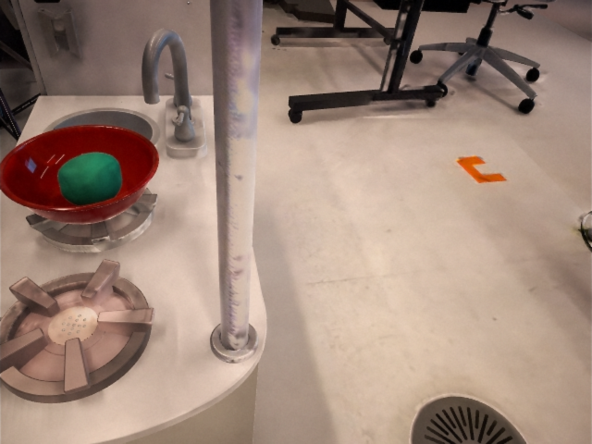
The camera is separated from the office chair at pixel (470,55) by 1868 mm.
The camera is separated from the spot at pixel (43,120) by 659 mm.
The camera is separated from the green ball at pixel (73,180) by 445 mm.
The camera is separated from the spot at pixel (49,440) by 331 mm.
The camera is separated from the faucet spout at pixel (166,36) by 537 mm.
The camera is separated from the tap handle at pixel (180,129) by 608 mm.
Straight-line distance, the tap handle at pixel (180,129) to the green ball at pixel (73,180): 197 mm.
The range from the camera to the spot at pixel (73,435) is 336 mm.
